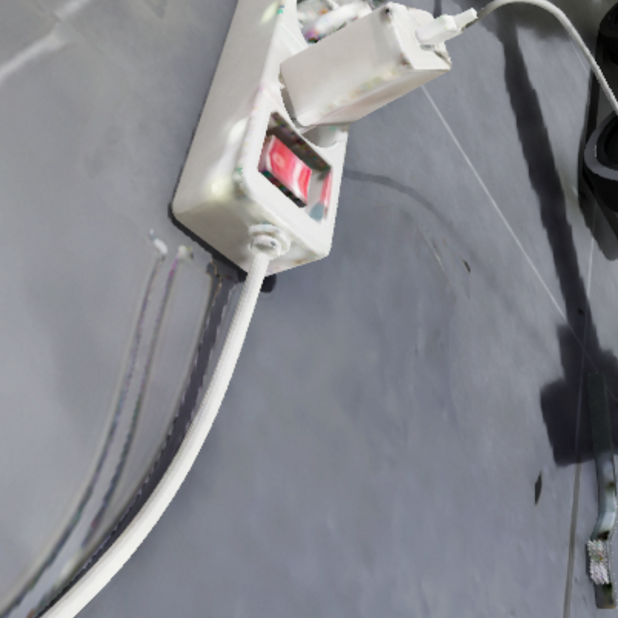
pixel (x=323, y=59) camera depth - 0.275 meters
more remote of pixel (x=592, y=100) and pixel (x=268, y=188) - pixel (x=592, y=100)
straight-line distance pixel (x=332, y=80) to pixel (x=592, y=100) - 0.633 meters
range to the white charger near (x=402, y=36) - 0.257 meters
